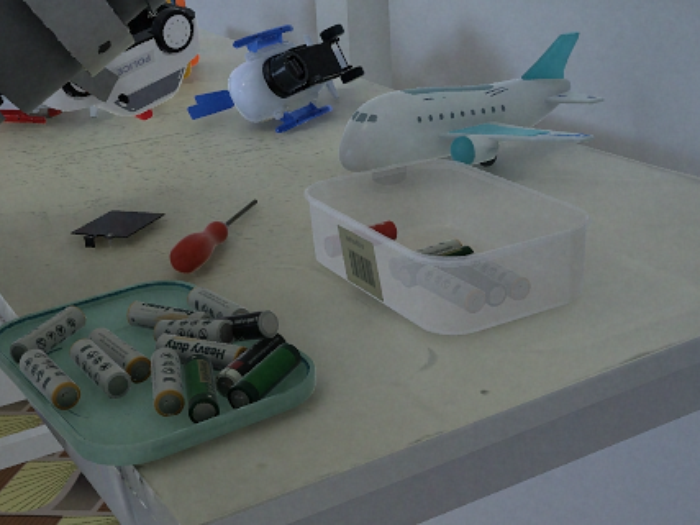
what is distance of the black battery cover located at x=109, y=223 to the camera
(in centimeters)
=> 77.0
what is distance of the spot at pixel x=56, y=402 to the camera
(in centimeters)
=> 51.5
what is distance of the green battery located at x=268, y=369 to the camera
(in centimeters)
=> 51.9
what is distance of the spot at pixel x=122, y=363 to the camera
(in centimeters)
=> 54.0
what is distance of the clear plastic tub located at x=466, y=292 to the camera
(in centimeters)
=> 56.5
